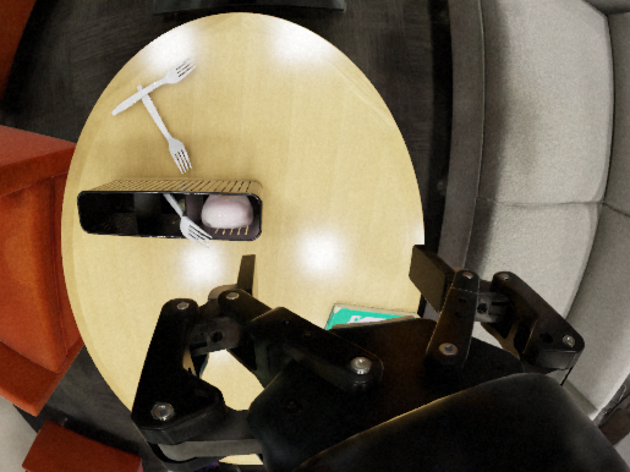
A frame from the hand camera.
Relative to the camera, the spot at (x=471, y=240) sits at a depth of 0.781 m.
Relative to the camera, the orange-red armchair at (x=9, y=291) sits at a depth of 0.567 m.
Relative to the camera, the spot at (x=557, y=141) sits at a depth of 0.620 m.
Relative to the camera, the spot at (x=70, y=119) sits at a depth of 0.796 m.
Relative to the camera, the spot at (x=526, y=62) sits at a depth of 0.541 m.
